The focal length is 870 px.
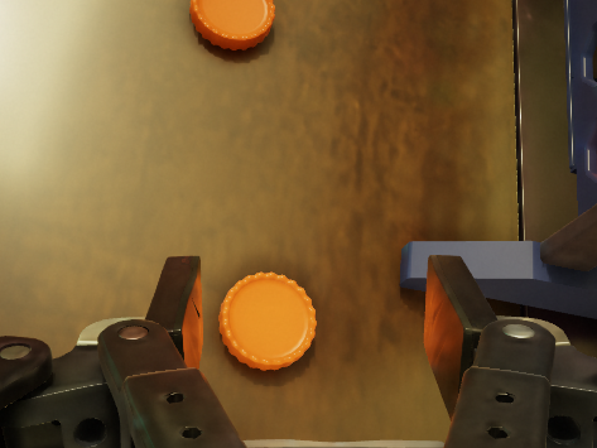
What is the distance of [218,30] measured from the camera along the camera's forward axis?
321 mm

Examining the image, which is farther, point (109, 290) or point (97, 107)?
point (97, 107)

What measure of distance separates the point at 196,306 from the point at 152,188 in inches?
5.29

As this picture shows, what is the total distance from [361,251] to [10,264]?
119 millimetres

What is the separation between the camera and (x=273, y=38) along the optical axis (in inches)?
13.14

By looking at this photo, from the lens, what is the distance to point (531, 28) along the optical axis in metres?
0.371

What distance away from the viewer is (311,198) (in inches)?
12.29

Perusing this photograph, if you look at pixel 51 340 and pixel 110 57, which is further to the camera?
pixel 110 57

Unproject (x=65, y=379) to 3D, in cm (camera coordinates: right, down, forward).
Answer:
(-3.7, 2.5, 13.9)

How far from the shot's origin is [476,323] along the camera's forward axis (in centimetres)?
15.4

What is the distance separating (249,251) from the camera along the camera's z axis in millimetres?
298

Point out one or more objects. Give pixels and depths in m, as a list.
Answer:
- orange disc (261, 332): 0.282 m

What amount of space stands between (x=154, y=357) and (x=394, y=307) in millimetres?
180

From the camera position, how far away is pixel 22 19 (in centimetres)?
30.8

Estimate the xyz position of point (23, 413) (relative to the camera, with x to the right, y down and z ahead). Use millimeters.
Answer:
(-42, 29, 134)

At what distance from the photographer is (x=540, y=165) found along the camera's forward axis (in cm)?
34.6

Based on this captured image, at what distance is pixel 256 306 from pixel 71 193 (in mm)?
72
